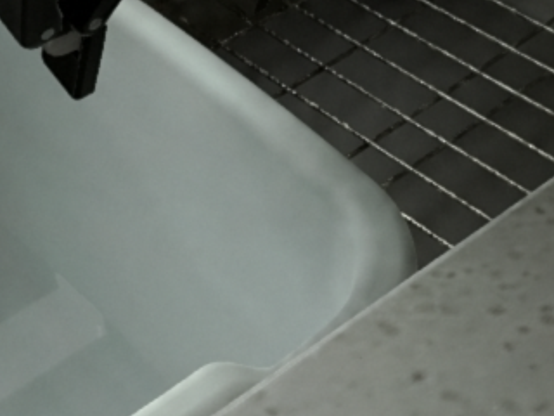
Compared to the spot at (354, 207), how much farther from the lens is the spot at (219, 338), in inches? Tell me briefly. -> Estimated 3.7 inches.
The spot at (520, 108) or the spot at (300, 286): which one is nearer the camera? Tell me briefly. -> Pretty sure it's the spot at (300, 286).
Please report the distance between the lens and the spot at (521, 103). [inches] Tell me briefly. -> 32.0 inches, roughly.
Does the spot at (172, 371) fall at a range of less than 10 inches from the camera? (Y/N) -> N
